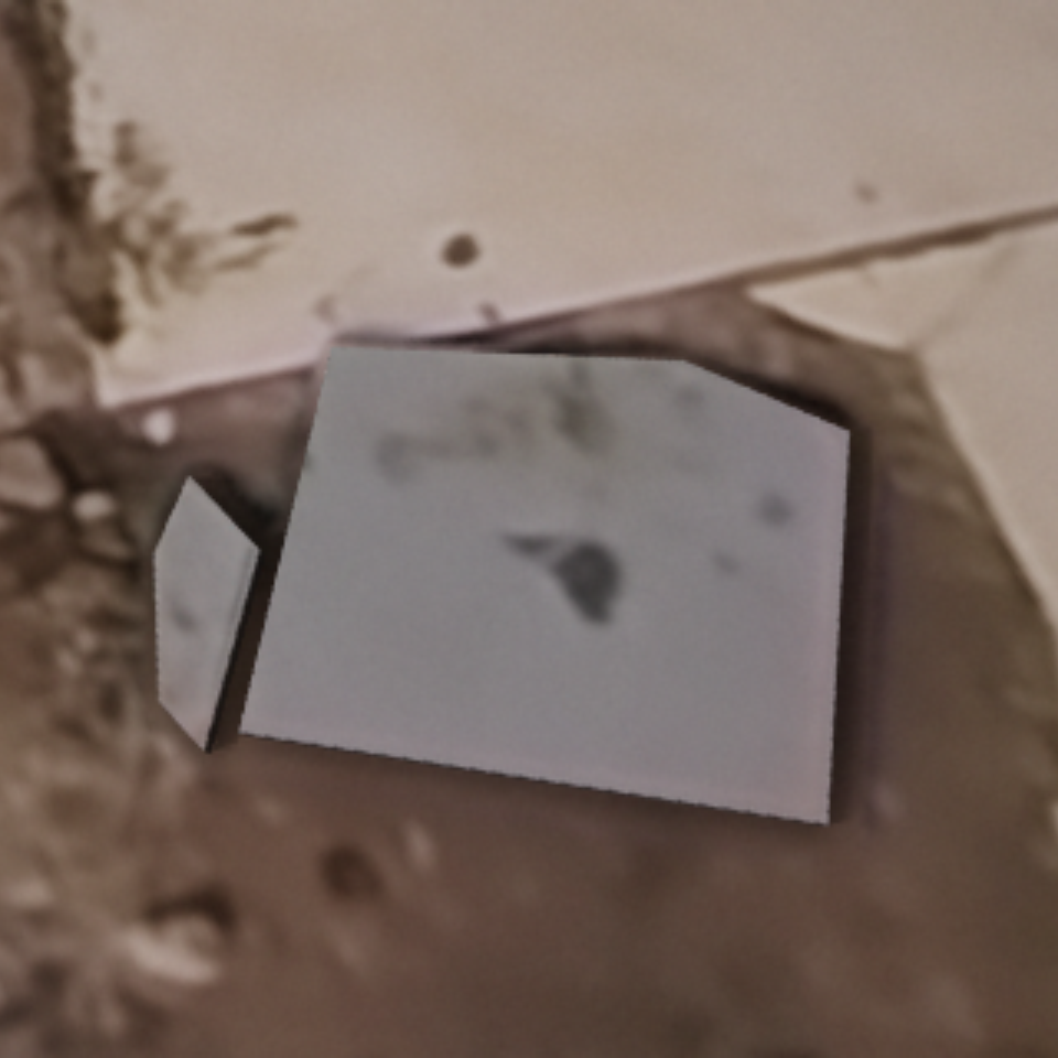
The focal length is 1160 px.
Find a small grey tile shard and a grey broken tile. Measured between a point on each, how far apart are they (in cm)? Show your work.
Small grey tile shard: pixel (206, 576), depth ≈ 37.2 cm
Grey broken tile: pixel (474, 586), depth ≈ 37.2 cm
Difference across the image ≈ 8.6 cm
Depth difference = 37.2 - 37.2 = 0.0 cm
Straight-line distance = √(difference across the image² + depth difference²) = √(8.6² + 0.0²) = 8.6 cm
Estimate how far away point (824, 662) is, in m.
0.37
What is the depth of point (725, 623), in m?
0.37
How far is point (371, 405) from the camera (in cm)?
39.0
